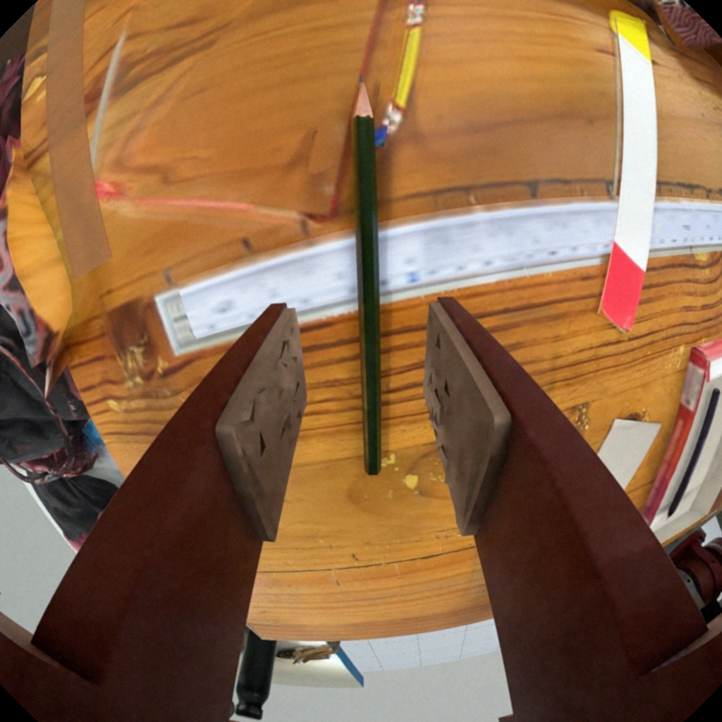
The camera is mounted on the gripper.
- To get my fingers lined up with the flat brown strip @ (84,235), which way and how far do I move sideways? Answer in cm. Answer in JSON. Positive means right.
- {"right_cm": -12.6}
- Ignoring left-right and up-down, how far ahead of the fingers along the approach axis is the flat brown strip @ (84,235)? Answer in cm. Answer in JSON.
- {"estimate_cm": 5.7}
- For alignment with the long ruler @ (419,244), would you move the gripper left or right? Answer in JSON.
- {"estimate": "right"}
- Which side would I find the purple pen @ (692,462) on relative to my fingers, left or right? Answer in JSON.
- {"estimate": "right"}
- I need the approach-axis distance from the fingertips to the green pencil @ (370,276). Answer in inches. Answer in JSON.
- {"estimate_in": 1.9}
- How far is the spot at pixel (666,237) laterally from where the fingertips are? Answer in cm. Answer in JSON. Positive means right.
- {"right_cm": 14.7}
